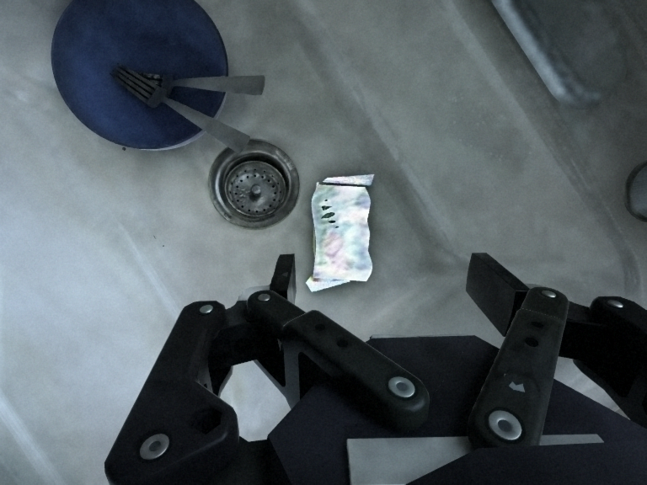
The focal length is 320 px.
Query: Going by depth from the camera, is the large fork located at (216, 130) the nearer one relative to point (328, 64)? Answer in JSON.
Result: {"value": true}
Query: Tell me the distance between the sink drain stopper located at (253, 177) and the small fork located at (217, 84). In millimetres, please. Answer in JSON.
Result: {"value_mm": 135}
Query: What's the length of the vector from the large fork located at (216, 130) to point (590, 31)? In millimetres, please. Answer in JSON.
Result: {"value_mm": 309}
